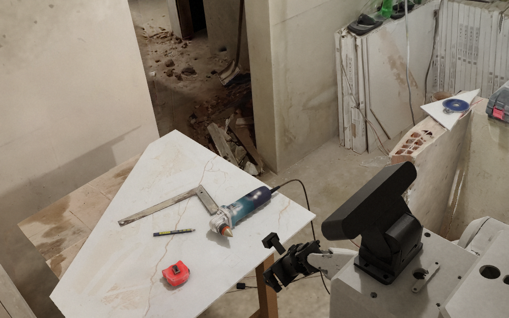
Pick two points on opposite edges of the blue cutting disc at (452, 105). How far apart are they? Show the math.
Actual size ≈ 12.0 cm
Endpoints: (442, 105), (469, 105)
Apparent size = 469 - 442 = 27 px
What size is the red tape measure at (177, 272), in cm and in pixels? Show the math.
Actual size ≈ 7.3 cm
Endpoints: (167, 279), (187, 267)
Apparent size = √((187 - 167)² + (279 - 267)²) = 23 px
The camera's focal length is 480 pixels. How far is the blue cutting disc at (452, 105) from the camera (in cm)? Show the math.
Distance from the camera = focal length × actual size / apparent size = 480 × 12.0 / 27 = 213.3 cm
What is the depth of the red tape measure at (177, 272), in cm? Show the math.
Distance from the camera = focal length × actual size / apparent size = 480 × 7.3 / 23 = 152.3 cm
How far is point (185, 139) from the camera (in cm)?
213.0
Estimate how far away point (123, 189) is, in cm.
190.0
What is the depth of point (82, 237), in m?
1.73
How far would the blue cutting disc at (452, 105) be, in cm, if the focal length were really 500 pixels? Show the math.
Distance from the camera = focal length × actual size / apparent size = 500 × 12.0 / 27 = 222.2 cm
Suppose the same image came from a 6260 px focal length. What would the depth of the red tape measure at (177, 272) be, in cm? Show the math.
Distance from the camera = focal length × actual size / apparent size = 6260 × 7.3 / 23 = 1986.9 cm
